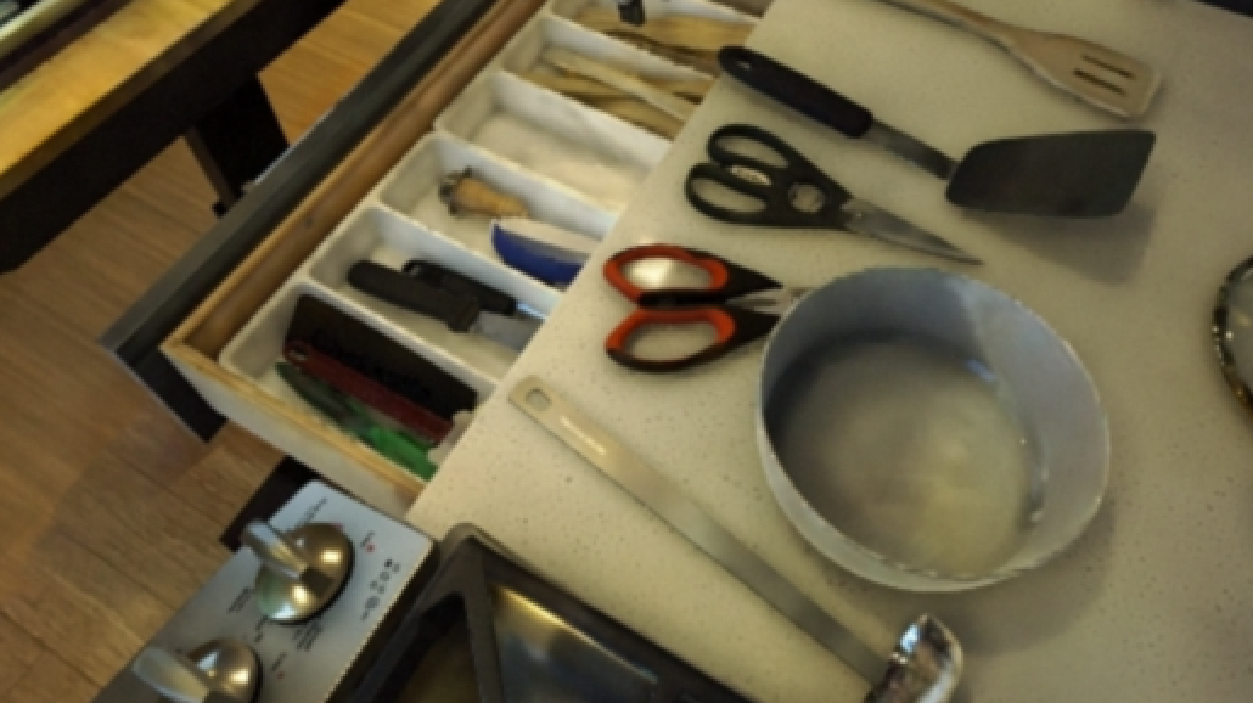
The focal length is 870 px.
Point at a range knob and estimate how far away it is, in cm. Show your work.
Position in the image: (285, 585)
Edge pixels: (291, 624), (298, 528)
Size in the image = √((298 - 291)² + (624 - 528)²) = 96 px
Real size ≈ 4.9 cm
Depth = focal length · real size / size in the image = 870 · 4.9 / 96 = 44.4 cm
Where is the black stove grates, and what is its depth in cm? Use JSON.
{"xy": [373, 696], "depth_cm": 39.9}
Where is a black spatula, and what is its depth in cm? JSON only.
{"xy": [1027, 171], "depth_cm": 57.7}
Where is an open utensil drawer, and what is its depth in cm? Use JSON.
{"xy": [212, 305], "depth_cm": 65.5}
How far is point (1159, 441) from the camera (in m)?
0.506
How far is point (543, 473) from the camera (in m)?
0.502
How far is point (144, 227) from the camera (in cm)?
176.1
